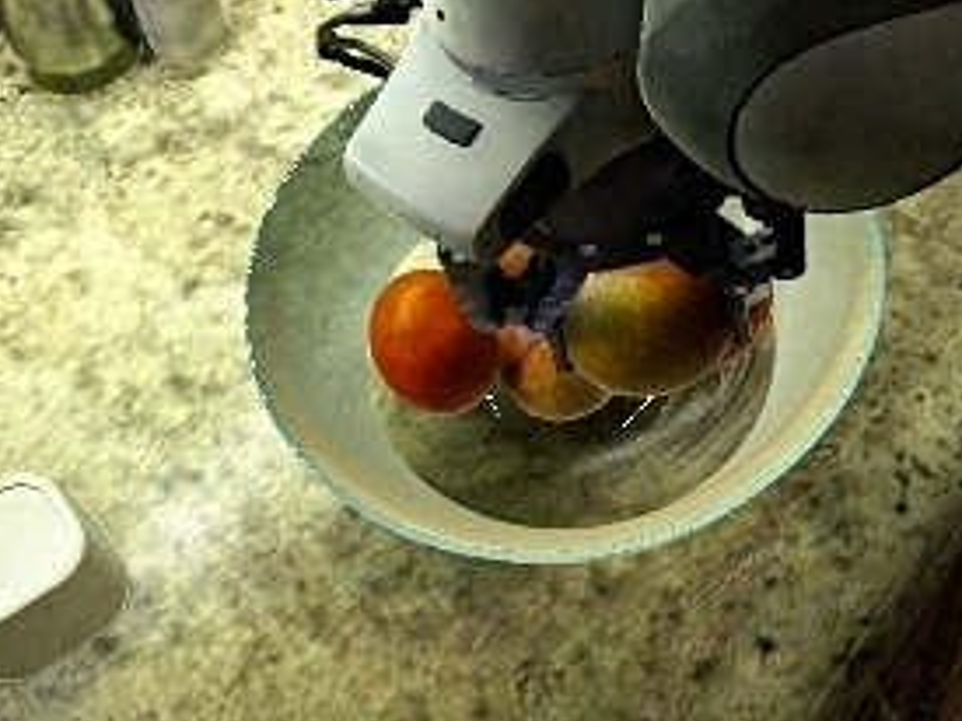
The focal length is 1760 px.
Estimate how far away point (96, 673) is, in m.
0.824
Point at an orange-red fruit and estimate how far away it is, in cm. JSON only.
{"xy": [421, 344], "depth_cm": 81.1}
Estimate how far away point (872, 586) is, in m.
0.814
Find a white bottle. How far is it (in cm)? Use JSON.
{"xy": [166, 12], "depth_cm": 99.6}
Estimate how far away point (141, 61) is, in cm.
103.8
